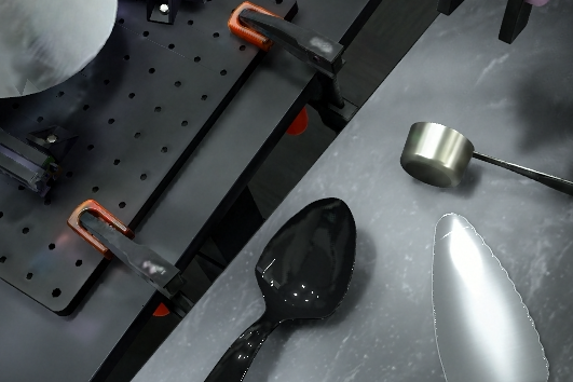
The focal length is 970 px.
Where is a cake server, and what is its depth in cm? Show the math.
Location: (495, 364)
Edges: (436, 337), (528, 310)
Size in pixels = √((528 - 436)² + (337 - 310)²) = 96 px
True size ≈ 5.6 cm
Distance from the camera = focal length × true size / size in pixels = 970 × 5.6 / 96 = 56.6 cm
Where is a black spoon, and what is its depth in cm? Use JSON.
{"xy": [327, 237], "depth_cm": 58.9}
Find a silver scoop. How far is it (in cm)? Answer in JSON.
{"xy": [440, 162], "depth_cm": 58.2}
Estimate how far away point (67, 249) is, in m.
0.701
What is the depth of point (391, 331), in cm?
58.0
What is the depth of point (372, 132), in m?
0.638
